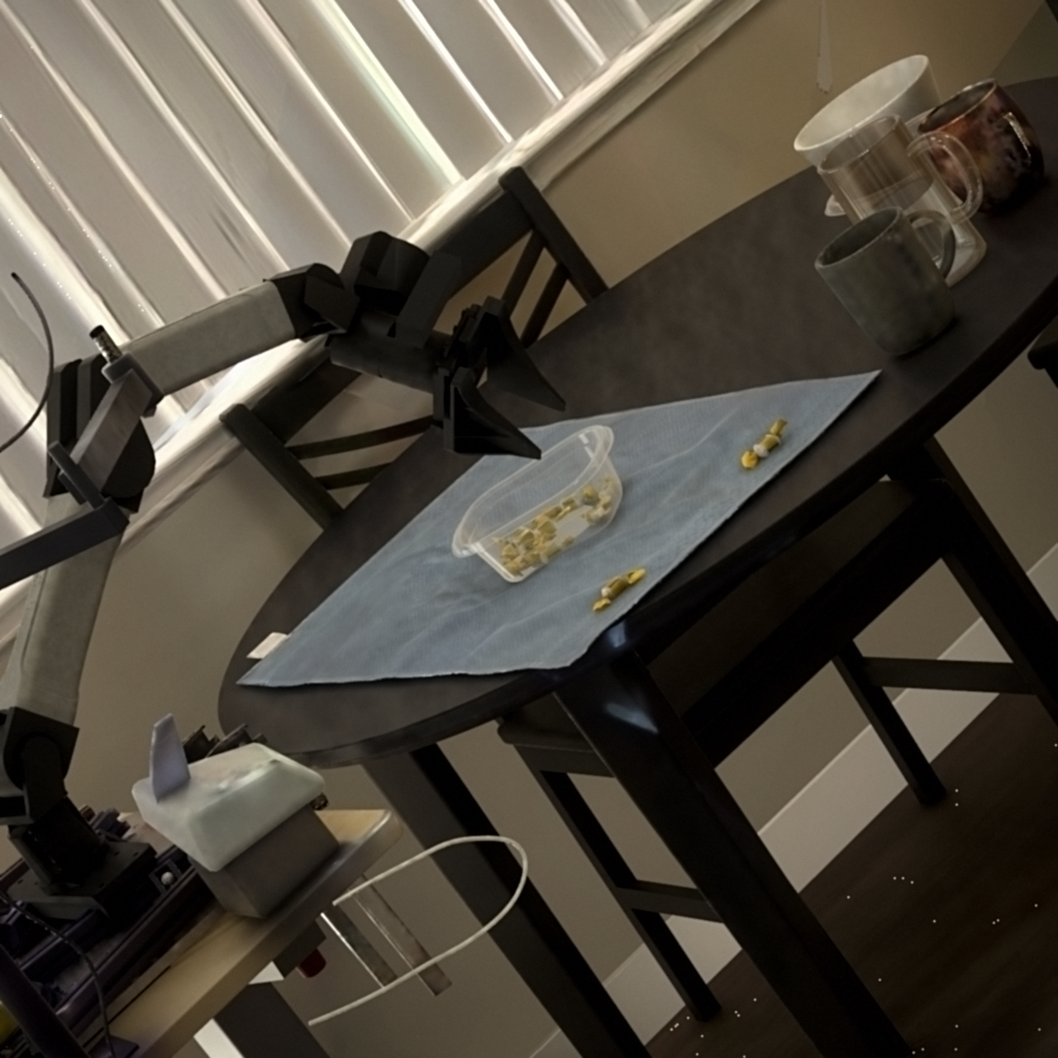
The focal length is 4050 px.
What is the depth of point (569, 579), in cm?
358.6
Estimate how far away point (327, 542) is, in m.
4.227
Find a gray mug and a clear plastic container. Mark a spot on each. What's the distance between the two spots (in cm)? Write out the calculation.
Gray mug: pixel (878, 294), depth ≈ 352.2 cm
Clear plastic container: pixel (588, 501), depth ≈ 362.9 cm
Gap across the image ≈ 30.7 cm
Depth gap = 362.9 - 352.2 = 10.7 cm
Straight-line distance = sqrt(gap across the image^2 + depth gap^2) = sqrt(30.7^2 + 10.7^2) = 32.5 cm
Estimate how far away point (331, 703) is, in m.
3.723
